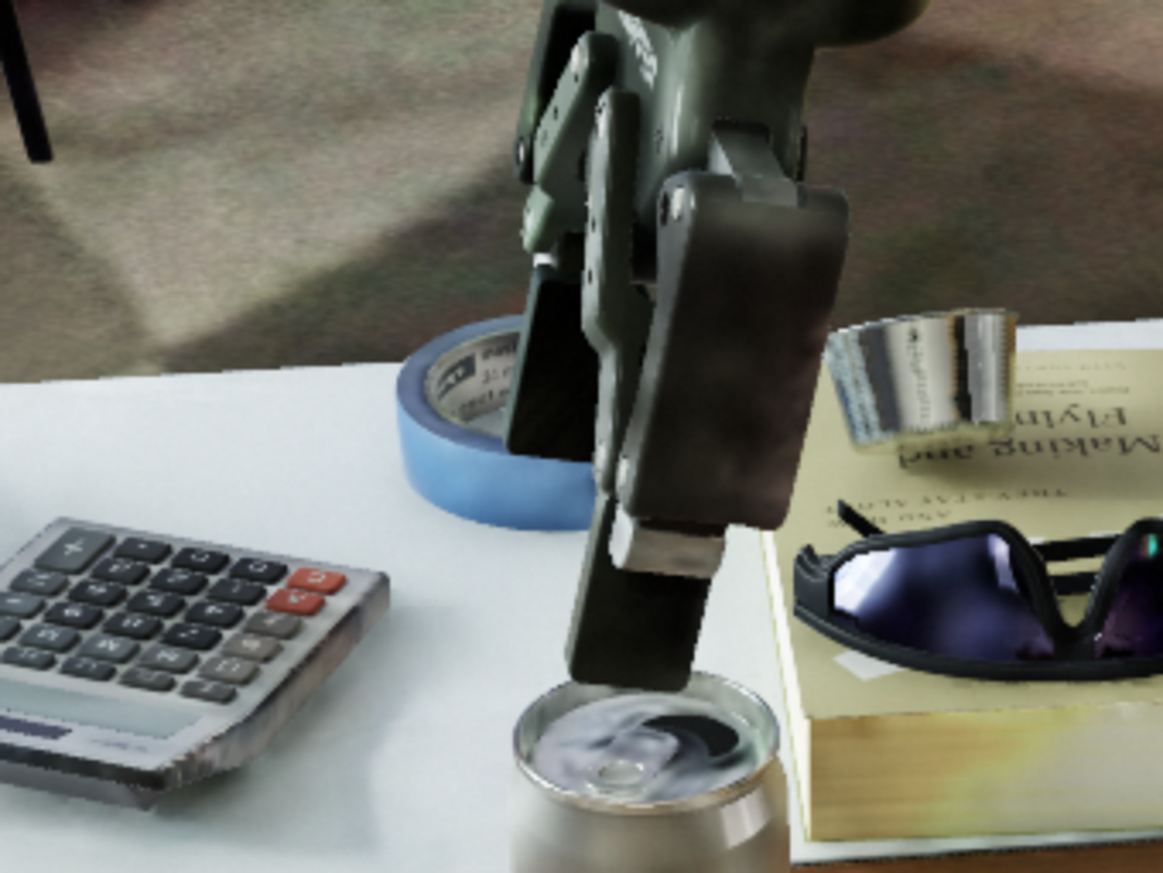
5 in wide hole, the metal measuring cup pass or not
Return a boolean.

true

Tell me the distance from the viewpoint to the metal measuring cup.

48.4 in

Determine the distance from the black glasses at (1161, 573) to the metal measuring cup at (877, 374).

4.5 in

